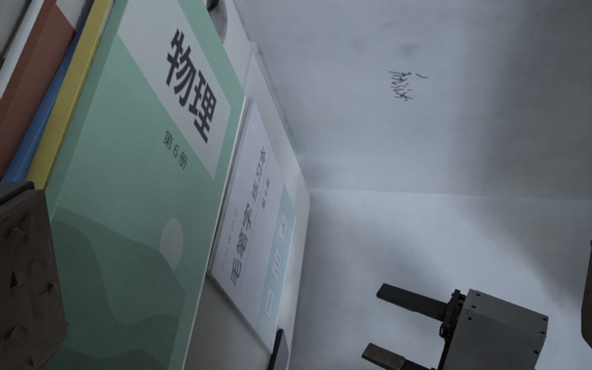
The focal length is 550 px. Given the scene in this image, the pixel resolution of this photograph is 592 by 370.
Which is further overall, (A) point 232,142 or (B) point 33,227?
(A) point 232,142

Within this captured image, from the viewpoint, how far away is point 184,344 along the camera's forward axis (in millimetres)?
374

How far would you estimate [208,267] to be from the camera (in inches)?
20.59

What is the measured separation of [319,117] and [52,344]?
0.701 metres

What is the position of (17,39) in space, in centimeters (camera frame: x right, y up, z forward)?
(-13.0, 6.8, 25.9)

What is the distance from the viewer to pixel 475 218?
3.025 ft

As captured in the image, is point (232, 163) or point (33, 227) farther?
point (232, 163)

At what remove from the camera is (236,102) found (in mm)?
448

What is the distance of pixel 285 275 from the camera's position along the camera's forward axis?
0.811 m

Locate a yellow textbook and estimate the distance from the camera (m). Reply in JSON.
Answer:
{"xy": [55, 132], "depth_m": 0.248}

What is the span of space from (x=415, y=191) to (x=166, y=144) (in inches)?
26.97

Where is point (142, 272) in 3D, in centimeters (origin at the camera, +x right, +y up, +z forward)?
(-8.6, -4.9, 31.0)

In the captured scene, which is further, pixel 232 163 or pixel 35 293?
pixel 232 163

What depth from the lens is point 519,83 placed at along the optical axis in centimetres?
64.2

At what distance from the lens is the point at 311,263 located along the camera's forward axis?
0.944 m

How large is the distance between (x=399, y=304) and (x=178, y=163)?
356 mm

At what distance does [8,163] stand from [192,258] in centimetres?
16.1

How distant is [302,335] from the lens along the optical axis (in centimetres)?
89.6
